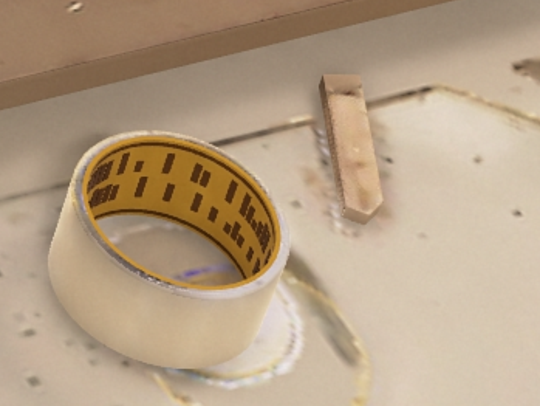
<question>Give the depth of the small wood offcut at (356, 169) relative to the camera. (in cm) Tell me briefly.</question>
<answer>About 124.3 cm.</answer>
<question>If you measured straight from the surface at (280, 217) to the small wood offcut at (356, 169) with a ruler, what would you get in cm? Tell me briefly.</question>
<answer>approx 9.6 cm</answer>
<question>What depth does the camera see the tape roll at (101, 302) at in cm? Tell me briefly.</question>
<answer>The depth is 112.6 cm.</answer>
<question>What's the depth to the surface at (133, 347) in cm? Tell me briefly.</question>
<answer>Close to 113.1 cm.</answer>
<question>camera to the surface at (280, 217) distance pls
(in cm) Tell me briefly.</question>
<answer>It's about 115.5 cm away.</answer>
